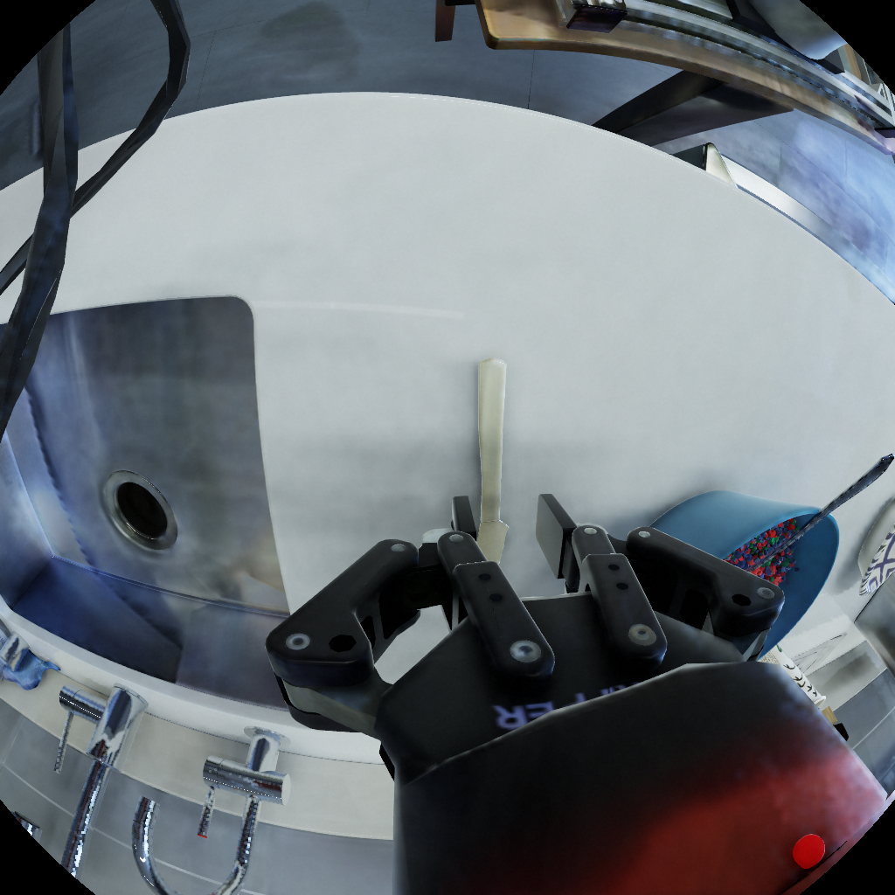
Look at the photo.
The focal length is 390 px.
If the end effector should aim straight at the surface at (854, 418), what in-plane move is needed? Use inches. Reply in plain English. 11.5 inches to the right and 1.9 inches up, roughly.
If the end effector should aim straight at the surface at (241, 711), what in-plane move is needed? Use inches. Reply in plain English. 9.5 inches to the left and 11.1 inches down, roughly.
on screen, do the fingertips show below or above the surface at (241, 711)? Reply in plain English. The fingertips appear above the surface at (241, 711) in the shot.
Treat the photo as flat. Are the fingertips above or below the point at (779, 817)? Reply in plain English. The fingertips appear above the point at (779, 817) in the photo.
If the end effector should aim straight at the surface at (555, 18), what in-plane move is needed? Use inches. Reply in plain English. 2.5 inches to the right and 14.0 inches up, roughly.
